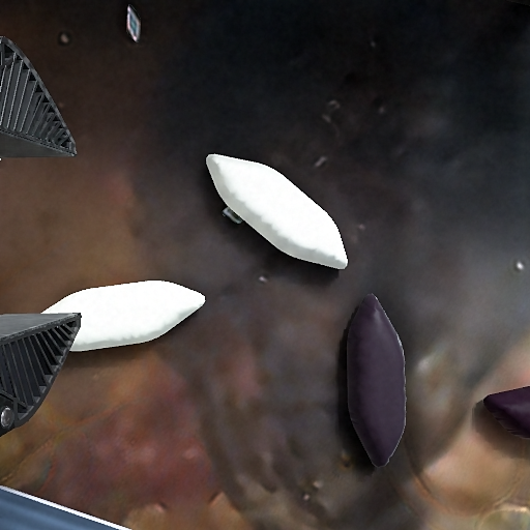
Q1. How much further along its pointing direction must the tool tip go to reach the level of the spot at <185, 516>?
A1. 6.4cm or so.

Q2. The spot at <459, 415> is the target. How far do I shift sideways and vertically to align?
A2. It needs 15.2cm to the right and 8.3cm down.

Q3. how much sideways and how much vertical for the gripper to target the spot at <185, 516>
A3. Just 3.0cm to the right and 12.4cm down.

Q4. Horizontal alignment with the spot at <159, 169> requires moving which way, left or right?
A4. That's right.

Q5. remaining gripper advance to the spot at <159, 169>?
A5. About 6.8cm, forward only.

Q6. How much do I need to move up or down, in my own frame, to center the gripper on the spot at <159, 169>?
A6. Moving 2.9cm up aligns it.

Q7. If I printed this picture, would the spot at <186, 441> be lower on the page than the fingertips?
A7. Yes.

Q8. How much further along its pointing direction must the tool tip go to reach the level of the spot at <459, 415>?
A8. About 9.0cm, forward only.

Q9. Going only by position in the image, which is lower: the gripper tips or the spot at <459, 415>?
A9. In the image, the spot at <459, 415> appears lower than the gripper tips.

